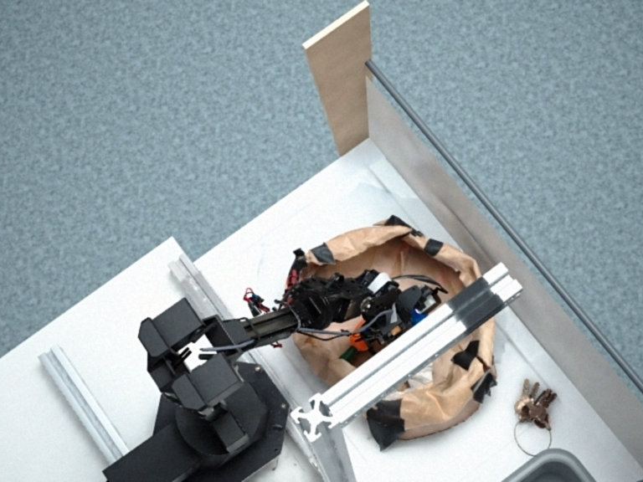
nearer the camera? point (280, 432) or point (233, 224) point (280, 432)
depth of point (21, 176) approx. 2.48 m
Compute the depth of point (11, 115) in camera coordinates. approx. 2.52 m
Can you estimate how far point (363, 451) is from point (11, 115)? approx. 1.32 m
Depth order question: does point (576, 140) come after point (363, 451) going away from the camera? yes
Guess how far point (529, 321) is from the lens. approx. 1.53 m
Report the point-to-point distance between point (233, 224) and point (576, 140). approx. 0.70 m
